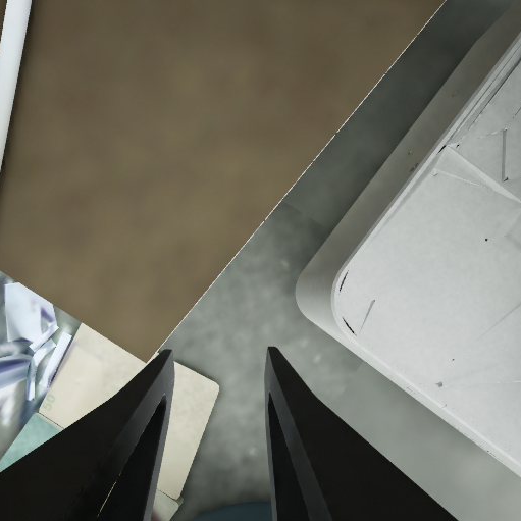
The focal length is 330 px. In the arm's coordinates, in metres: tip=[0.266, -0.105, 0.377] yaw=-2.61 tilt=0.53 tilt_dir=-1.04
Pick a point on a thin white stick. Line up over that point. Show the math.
Thin white stick: pixel (15, 25)
Spot straight below the gripper: (232, 297)
Gap right in the image ≈ -0.132 m
Gap up in the image ≈ 0.176 m
Image right, in the arm's axes = (cos(yaw), sin(yaw)) = (cos(-2.61), sin(-2.61)) = (-0.862, -0.507)
Image up, in the arm's axes = (-sin(yaw), cos(yaw)) = (0.507, -0.862)
Move = gap right · image right + gap up · image up = -0.132 · (-0.862, -0.507) + 0.176 · (0.507, -0.862) = (0.203, -0.085) m
Target = tip + move = (0.266, -0.105) + (0.203, -0.085) = (0.469, -0.190) m
Length of the move = √(0.203² + (-0.085)²) = 0.220 m
Already lined up (within 0.02 m)? 0.220 ≥ 0.02, so no
